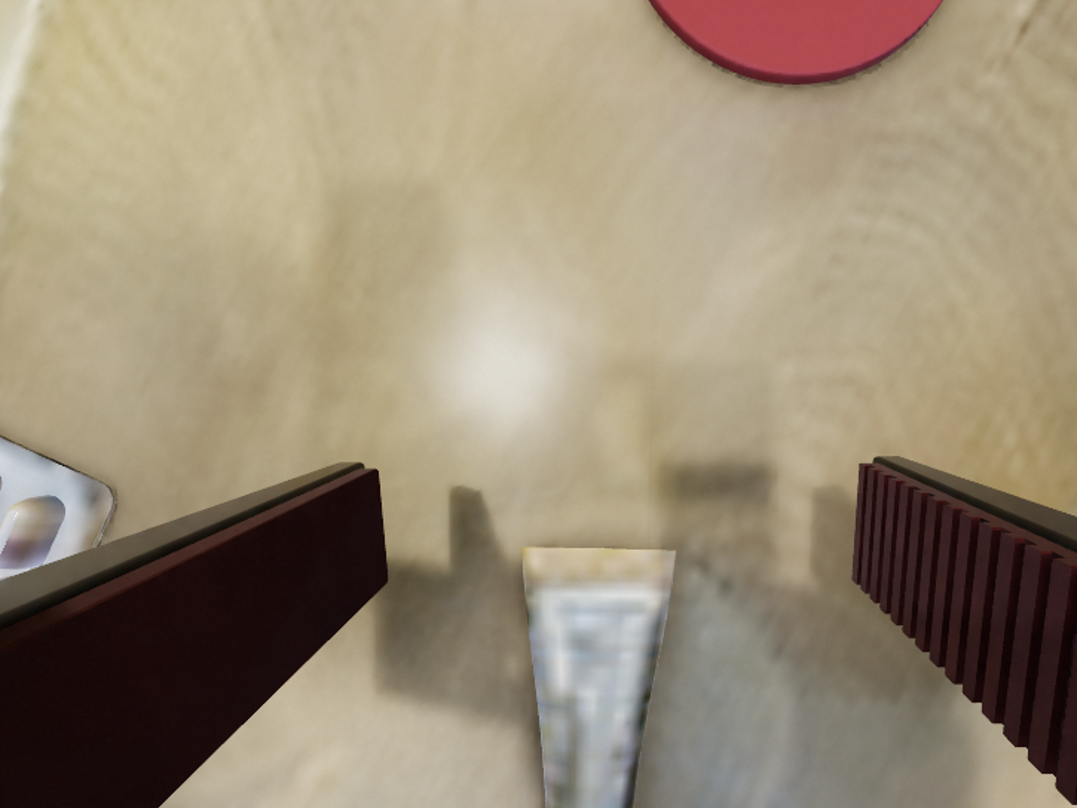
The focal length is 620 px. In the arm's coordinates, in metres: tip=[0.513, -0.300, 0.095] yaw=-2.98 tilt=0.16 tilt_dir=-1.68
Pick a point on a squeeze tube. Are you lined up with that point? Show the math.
Squeeze tube: pixel (587, 752)
Going straight down, the gripper lands at: (613, 492)
Error right in the picture ≈ -0.007 m
Error up in the picture ≈ -0.064 m
Picture right, in the arm's axes = (cos(yaw), sin(yaw)) = (cos(-2.98), sin(-2.98)) = (-0.987, -0.161)
Picture up, in the arm's axes = (-sin(yaw), cos(yaw)) = (0.161, -0.987)
Move = error right × picture right + error up × picture up = -0.007 × (-0.987, -0.161) + (-0.064) × (0.161, -0.987) = (-0.003, 0.064) m
Goal = tip + move = (0.513, -0.300) + (-0.003, 0.064) = (0.510, -0.236) m
Length of the move = √((-0.003)² + 0.064²) = 0.064 m
Lined up (within 0.02 m)? 0.064 ≥ 0.02, so no
